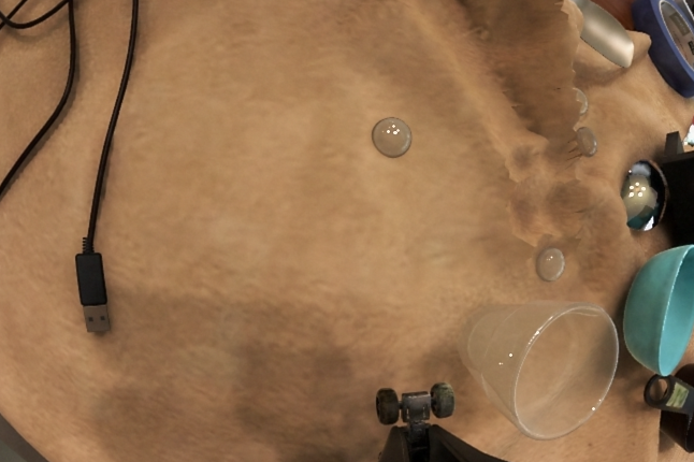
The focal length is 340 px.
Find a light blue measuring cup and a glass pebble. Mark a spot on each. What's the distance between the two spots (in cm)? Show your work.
Light blue measuring cup: pixel (647, 313), depth ≈ 11.6 cm
Glass pebble: pixel (390, 134), depth ≈ 14.2 cm
Gap in the image plane ≈ 14.4 cm
Depth gap = 14.2 − 11.6 = 2.6 cm
Distance = √(gap in the image plane² + depth gap²) = √(14.4² + 2.6²) = 14.6 cm
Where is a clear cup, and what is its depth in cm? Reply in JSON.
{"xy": [560, 343], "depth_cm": 12.3}
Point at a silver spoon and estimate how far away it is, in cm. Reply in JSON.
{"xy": [602, 35], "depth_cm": 18.1}
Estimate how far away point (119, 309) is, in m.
0.118
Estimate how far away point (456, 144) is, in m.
0.155
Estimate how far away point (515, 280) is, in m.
0.154
